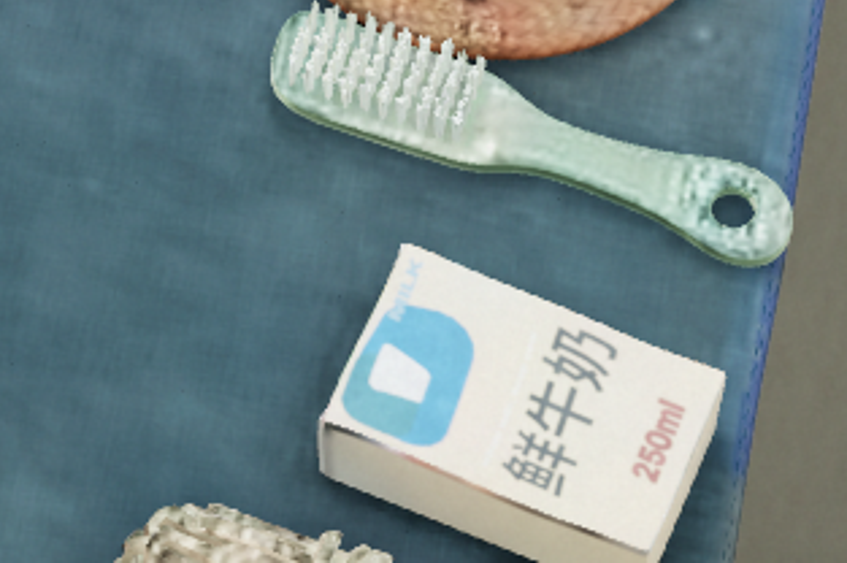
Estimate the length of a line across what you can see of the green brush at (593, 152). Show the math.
Physical size ≈ 17.1 cm
Opposite edges: (276, 44), (792, 220)
Apparent size = √((792 - 276)² + (220 - 44)²) = 545 px
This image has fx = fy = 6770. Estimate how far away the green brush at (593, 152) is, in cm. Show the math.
Depth = focal length × physical size / apparent size = 6770 × 17.1 / 545 = 212.4 cm
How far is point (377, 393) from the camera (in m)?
2.029
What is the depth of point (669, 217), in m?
2.101
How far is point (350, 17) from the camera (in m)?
2.113
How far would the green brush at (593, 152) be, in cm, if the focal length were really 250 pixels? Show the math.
Depth = focal length × physical size / apparent size = 250 × 17.1 / 545 = 7.8 cm
